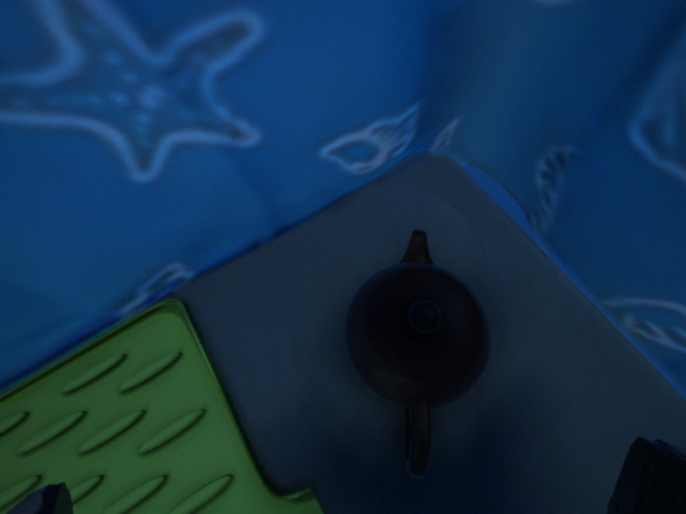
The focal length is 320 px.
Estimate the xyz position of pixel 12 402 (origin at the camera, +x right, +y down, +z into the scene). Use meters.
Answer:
(-0.215, 0.095, 0.210)

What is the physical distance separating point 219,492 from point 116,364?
0.106 m

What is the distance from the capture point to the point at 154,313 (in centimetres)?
22.6

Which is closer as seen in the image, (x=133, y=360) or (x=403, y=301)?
(x=403, y=301)

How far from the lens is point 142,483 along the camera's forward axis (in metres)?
0.187

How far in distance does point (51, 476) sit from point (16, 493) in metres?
0.018

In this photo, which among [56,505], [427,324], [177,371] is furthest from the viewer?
[177,371]

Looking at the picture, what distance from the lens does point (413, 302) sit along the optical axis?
156 mm

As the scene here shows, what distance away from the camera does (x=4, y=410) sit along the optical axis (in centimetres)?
20.9

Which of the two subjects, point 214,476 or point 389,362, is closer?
point 389,362

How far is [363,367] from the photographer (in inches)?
6.44

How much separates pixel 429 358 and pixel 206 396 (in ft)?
0.467

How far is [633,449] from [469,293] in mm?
104

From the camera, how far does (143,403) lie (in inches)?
8.02

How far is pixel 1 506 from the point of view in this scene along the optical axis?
18.5 cm

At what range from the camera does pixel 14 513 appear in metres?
0.060

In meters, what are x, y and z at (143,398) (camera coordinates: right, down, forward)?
(-0.127, 0.090, 0.205)
